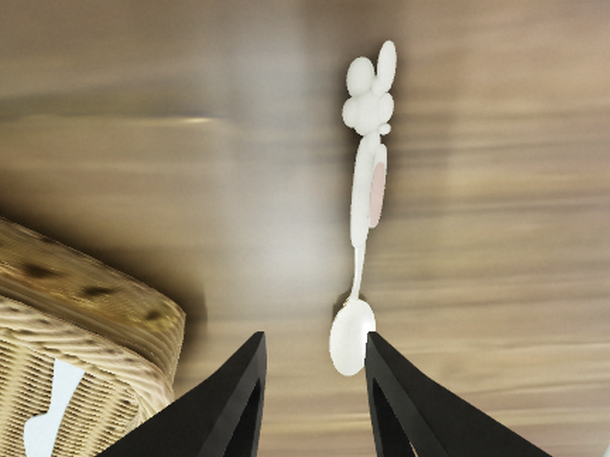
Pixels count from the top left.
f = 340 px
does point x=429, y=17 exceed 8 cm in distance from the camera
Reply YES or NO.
YES
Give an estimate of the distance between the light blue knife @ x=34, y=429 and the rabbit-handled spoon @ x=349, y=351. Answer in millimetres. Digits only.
244
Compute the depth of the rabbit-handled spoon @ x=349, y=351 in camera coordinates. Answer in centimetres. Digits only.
21.7
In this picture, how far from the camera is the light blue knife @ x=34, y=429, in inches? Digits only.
9.8
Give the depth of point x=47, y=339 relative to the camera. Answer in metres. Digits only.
0.142
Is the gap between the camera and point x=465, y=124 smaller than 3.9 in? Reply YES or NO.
NO
